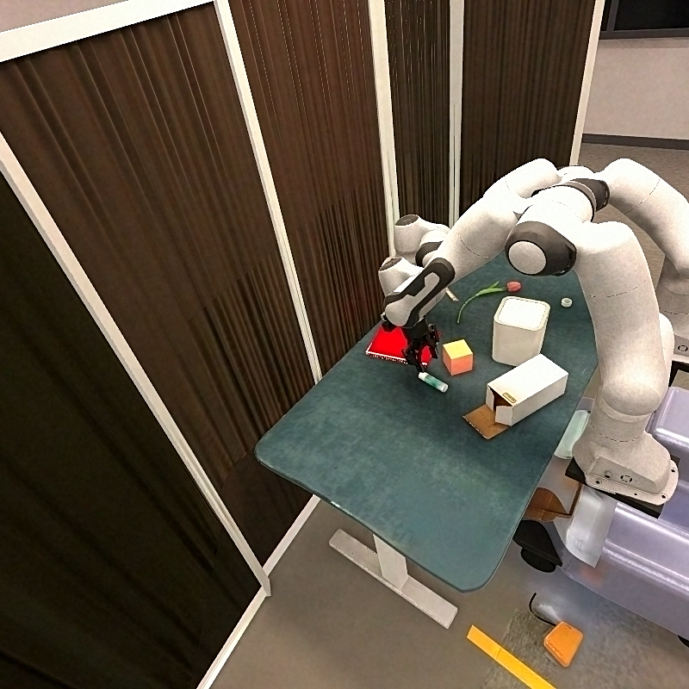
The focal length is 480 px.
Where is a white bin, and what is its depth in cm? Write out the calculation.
Position in the image: (514, 338)
Opposite edges: (510, 364), (525, 298)
Span in pixels = sqrt((525 - 510)**2 + (364 - 298)**2) = 68 px
Real span ~ 20.6 cm
Distance = focal length * real span / span in pixels = 480 * 20.6 / 68 = 145.4 cm
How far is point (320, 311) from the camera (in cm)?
164.6
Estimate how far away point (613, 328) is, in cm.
86.8
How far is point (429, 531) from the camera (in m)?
1.110
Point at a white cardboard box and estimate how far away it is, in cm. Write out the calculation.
Position in the image: (488, 420)
Opposite edges: (470, 423), (559, 367)
Span in pixels = sqrt((559 - 470)**2 + (423 - 367)**2) = 105 px
Real span ~ 29.0 cm
Distance = focal length * real span / span in pixels = 480 * 29.0 / 105 = 132.6 cm
